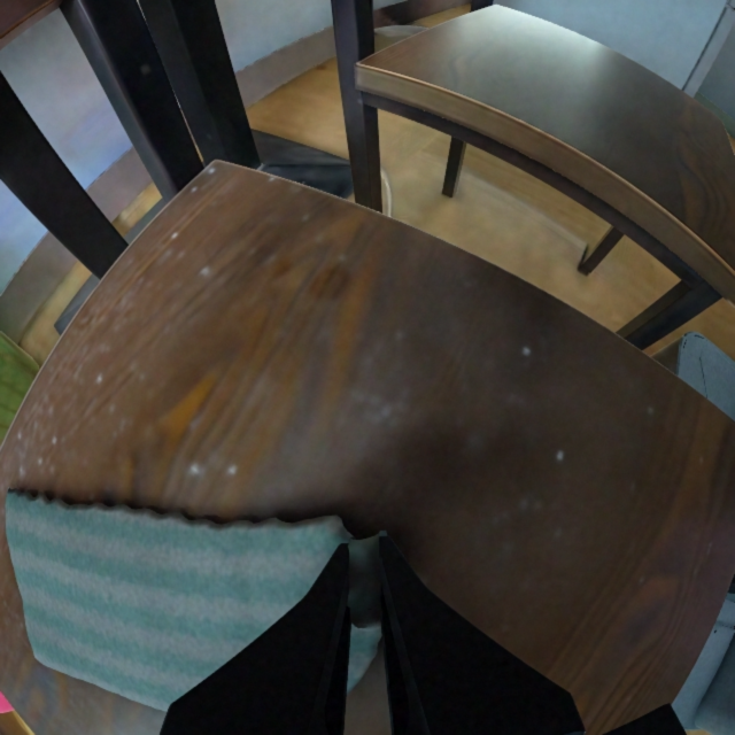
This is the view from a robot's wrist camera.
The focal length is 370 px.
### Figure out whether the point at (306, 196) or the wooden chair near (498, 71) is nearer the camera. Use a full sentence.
In the depth comparison of the wooden chair near (498, 71) and the point at (306, 196), the closer one is the point at (306, 196).

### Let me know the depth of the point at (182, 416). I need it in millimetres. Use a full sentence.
The camera sees the point at (182, 416) at a depth of 134 millimetres.

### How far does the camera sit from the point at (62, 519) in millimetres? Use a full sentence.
The point at (62, 519) has a depth from the camera of 112 millimetres.

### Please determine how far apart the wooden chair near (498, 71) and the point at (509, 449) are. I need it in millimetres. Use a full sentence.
As the crow flies, the wooden chair near (498, 71) to the point at (509, 449) is 306 millimetres.

